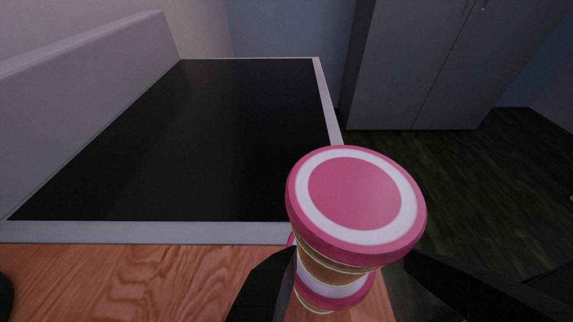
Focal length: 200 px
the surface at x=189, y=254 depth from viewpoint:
10.9 in.
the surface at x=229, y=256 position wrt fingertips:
Left: 4.9 in, then down: 2.4 in, then forward: 5.0 in.
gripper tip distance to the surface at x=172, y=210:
11.3 in.
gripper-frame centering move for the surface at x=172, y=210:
Left: 9.1 in, then down: 0.4 in.
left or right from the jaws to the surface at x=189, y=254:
Left.
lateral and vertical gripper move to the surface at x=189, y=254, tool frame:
Left: 7.1 in, then down: 2.4 in.
